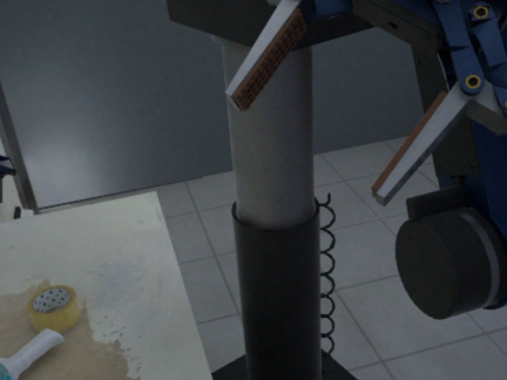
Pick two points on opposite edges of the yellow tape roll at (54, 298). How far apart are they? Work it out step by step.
True size ≈ 9.6 cm
Edge pixels: (30, 317), (78, 301)
Apparent size = sqrt((78 - 30)^2 + (317 - 301)^2) = 51 px
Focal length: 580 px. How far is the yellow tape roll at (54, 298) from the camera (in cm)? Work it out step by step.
Distance from the camera = focal length * true size / apparent size = 580 * 9.6 / 51 = 109.2 cm
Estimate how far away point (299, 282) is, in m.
1.04
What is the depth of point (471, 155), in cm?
40.2
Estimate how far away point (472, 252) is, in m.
0.39
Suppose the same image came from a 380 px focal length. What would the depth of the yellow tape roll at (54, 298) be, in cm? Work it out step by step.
Distance from the camera = focal length * true size / apparent size = 380 * 9.6 / 51 = 71.5 cm
